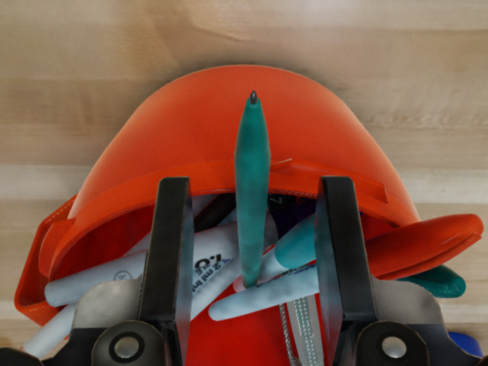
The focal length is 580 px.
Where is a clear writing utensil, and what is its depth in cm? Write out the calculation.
Pixel: (299, 319)
Edge pixels: (284, 335), (320, 329)
Size in the image = sqrt((320 - 284)^2 + (335 - 329)^2) = 36 px
Actual size: about 1.5 cm
Distance = focal length * actual size / size in the image = 580 * 1.5 / 36 = 24.2 cm
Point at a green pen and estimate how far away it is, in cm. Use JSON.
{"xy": [246, 197], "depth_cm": 14.3}
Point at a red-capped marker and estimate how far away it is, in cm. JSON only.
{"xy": [304, 281], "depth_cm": 20.0}
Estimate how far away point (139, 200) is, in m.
0.17
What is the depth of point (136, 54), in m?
0.23
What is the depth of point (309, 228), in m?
0.17
